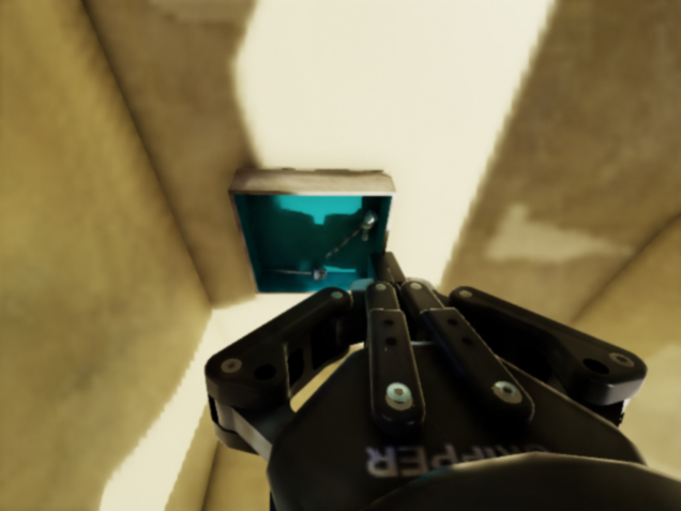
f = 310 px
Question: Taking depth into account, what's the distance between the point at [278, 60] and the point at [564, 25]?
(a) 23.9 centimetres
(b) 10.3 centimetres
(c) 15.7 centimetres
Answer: b

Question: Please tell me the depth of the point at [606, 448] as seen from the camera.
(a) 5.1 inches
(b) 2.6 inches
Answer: b

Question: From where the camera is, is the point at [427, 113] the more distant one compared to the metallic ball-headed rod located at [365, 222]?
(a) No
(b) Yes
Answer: a

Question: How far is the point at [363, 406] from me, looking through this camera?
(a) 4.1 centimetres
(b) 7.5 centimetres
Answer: b

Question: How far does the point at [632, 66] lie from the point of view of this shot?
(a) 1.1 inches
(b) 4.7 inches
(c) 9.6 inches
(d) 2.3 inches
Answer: b

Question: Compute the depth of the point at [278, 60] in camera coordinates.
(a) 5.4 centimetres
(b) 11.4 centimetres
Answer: b

